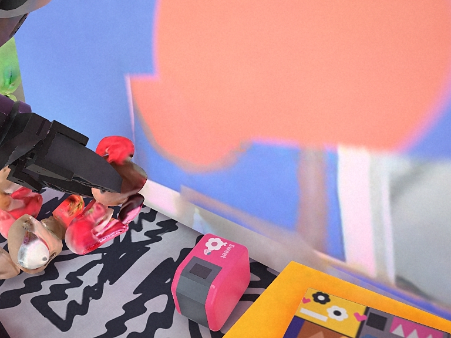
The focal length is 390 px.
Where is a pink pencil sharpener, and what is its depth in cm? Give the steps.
Position in the image: (216, 259)
Endpoints: (191, 319), (230, 241)
Apparent span = √((230 − 191)² + (319 − 241)²) = 87 px
True span ≈ 9.0 cm
Depth = focal length × true span ÷ apparent span = 390 × 9.0 ÷ 87 = 40.3 cm
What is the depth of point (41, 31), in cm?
61.0
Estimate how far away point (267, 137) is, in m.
0.403
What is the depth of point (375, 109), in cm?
32.5
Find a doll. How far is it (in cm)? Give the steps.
Position in the image: (90, 225)
Endpoints: (92, 192), (140, 209)
Apparent span = √((140 − 92)² + (209 − 192)²) = 51 px
True span ≈ 5.0 cm
Depth = focal length × true span ÷ apparent span = 390 × 5.0 ÷ 51 = 38.2 cm
